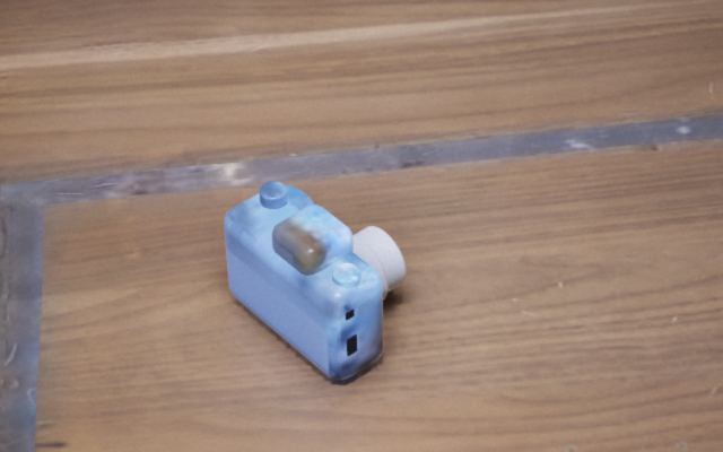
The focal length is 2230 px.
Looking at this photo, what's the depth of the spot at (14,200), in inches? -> 40.7 inches
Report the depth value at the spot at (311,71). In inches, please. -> 43.3 inches
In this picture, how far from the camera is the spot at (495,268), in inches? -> 39.1 inches
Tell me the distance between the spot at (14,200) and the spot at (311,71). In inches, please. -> 6.5 inches
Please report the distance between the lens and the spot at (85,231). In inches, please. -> 40.0 inches
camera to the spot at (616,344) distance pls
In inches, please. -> 37.6 inches
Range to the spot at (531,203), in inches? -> 40.3 inches
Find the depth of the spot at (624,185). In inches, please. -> 40.6 inches
